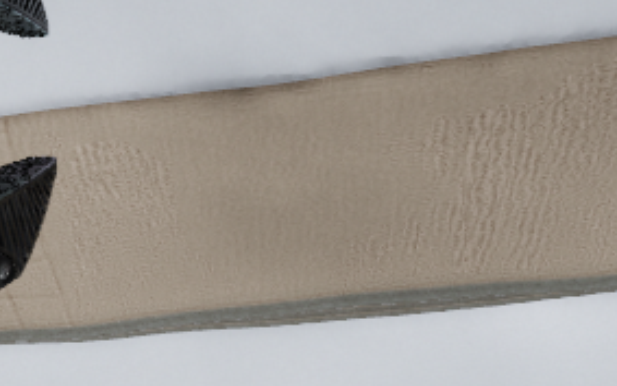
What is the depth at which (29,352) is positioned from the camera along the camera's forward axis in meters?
0.350

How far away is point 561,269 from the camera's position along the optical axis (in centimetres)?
36.7

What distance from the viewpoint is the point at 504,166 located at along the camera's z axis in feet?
1.076

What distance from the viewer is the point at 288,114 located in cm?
29.1

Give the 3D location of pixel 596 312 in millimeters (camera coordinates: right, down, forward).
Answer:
(181, 74, 394)

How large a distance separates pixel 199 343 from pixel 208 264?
0.067m

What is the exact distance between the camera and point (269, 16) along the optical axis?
0.270 m

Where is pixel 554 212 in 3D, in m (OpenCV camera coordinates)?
(0.142, 0.008, 0.348)

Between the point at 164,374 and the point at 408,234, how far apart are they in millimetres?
196

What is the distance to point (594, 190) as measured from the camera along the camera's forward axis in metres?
0.344

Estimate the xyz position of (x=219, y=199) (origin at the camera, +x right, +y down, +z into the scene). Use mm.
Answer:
(-57, 3, 311)

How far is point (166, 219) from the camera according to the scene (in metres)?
0.313

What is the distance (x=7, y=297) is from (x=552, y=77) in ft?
1.166

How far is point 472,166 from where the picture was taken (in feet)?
1.066

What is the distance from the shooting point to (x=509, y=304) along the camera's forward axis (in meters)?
0.377
